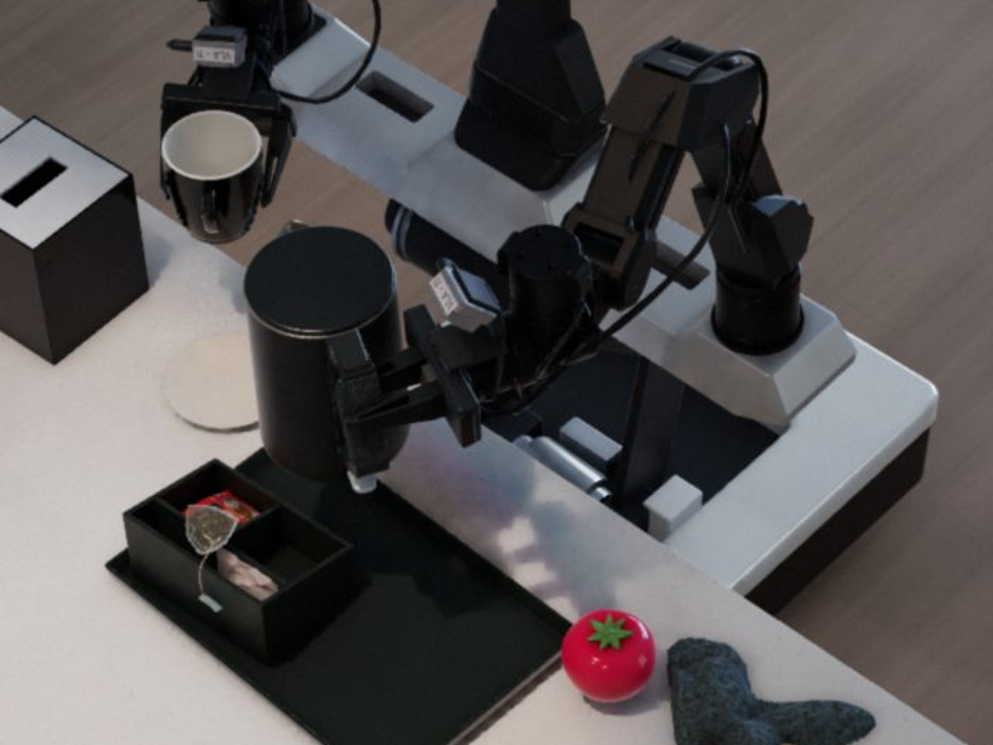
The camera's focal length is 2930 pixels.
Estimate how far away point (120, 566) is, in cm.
258.4
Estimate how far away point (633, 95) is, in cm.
236.3
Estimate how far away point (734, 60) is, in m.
2.424
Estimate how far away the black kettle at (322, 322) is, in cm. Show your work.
Actual size ≈ 21.6 cm
Edges: (313, 224), (339, 481)
Apparent size = √((339 - 313)² + (481 - 224)²) = 258 px
Distance from the camera = focal length · actual size / apparent size = 2930 · 21.6 / 258 = 245.3 cm
